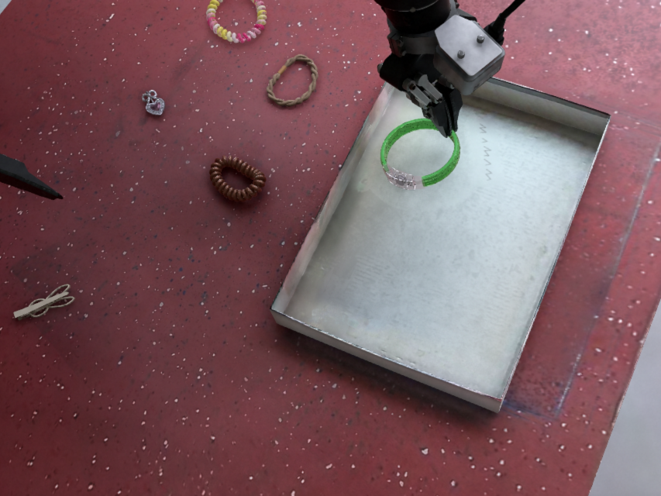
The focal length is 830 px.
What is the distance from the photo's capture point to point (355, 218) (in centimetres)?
78.6

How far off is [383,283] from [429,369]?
0.298 feet

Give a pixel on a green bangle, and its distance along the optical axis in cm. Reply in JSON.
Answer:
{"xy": [400, 180], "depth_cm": 76.4}

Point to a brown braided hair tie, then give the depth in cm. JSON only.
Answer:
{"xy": [304, 96], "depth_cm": 84.9}

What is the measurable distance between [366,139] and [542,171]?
170 millimetres

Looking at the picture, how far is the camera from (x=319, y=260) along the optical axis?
772mm

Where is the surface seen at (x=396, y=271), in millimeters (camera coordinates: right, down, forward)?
(60, 22, 757)

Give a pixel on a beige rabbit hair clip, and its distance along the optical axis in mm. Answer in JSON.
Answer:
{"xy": [26, 311], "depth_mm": 778}

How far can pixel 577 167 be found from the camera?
779mm

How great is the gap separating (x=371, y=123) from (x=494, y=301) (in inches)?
8.38

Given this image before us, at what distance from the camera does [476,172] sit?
78.9 cm

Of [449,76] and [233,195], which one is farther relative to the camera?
[233,195]

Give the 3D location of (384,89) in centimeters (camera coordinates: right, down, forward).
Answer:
(5.3, -15.5, 81.0)

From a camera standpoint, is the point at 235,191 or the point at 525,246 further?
the point at 235,191

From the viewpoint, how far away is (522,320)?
72.2cm

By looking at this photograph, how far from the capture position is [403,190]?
793 mm

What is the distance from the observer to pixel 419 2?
61.4 cm

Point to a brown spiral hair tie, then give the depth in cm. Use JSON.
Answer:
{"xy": [259, 177], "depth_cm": 79.8}

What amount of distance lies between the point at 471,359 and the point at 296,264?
0.573 feet

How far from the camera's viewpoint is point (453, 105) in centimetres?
74.8

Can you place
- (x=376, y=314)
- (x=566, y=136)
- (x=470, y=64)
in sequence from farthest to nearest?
(x=566, y=136) > (x=376, y=314) > (x=470, y=64)
